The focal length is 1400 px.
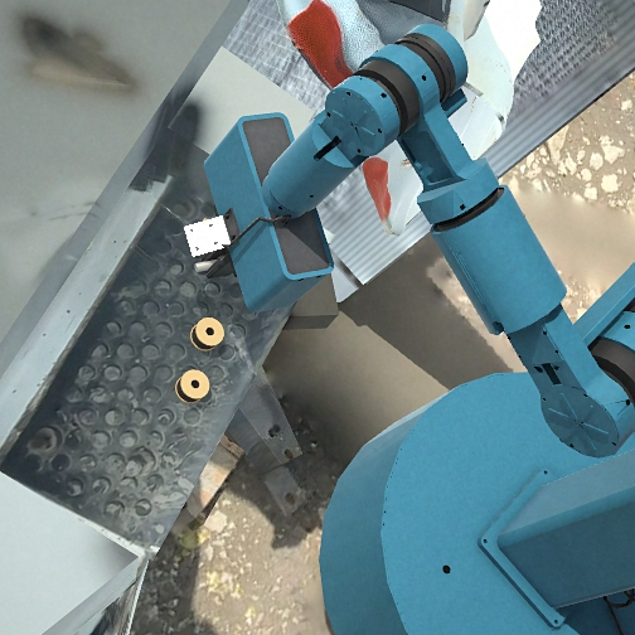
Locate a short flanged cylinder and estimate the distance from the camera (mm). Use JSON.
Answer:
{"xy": [213, 333], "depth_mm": 1230}

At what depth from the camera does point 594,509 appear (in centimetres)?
184.9

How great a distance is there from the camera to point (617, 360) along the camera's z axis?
3.542ft

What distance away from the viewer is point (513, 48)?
121.4cm

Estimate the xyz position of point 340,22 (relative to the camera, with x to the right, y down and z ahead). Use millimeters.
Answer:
(26, -327, 1554)

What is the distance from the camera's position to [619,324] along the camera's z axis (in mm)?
1104

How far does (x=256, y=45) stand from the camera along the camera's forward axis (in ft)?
7.045

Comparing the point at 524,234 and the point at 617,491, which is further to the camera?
the point at 617,491

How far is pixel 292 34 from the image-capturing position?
5.352ft

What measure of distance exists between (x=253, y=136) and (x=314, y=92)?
1.011 meters

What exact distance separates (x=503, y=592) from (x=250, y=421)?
478 mm

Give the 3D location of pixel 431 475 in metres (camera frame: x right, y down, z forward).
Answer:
(0.170, 0.235, 2.074)

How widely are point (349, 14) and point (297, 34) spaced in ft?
0.348

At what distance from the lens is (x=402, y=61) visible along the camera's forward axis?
99.7 centimetres

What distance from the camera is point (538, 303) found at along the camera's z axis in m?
1.037

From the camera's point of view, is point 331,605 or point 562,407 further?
point 331,605

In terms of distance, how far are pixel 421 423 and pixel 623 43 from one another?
0.677 meters

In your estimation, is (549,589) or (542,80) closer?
(542,80)
